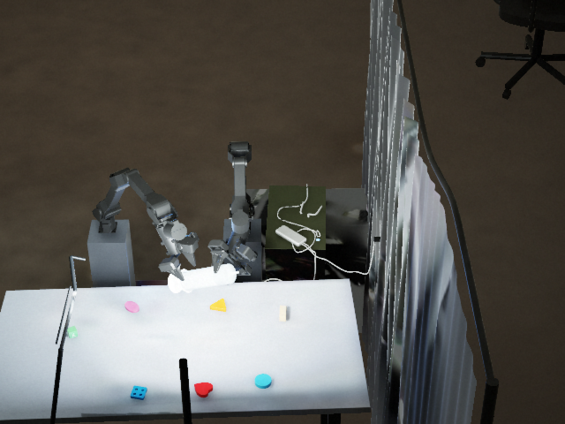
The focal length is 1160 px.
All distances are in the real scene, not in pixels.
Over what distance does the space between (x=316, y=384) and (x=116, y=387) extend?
635 mm

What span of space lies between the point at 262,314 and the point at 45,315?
741mm

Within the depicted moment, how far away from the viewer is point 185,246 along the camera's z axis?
3853 mm

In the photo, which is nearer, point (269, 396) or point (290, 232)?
point (269, 396)

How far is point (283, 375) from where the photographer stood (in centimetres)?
374.1

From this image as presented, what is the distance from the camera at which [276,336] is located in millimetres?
3884

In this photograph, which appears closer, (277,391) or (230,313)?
(277,391)

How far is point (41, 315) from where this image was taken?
397.1cm

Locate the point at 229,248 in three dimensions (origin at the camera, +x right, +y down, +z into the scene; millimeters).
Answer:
(-176, 123, 3896)

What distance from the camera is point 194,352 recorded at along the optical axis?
3.829 m

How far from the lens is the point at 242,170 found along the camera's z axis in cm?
399.8

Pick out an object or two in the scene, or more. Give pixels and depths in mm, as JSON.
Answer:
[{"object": "small hub", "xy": [286, 234], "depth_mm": 4393}, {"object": "syringe", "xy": [199, 276], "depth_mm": 3896}]

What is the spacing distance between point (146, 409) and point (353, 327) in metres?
0.760

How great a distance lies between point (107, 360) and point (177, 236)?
1.529ft

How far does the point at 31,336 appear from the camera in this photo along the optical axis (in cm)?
388.9

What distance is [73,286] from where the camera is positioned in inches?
136.01

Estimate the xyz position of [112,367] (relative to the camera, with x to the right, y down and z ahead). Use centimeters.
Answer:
(-55.1, 50.2, 377.5)

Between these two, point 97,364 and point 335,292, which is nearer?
point 97,364
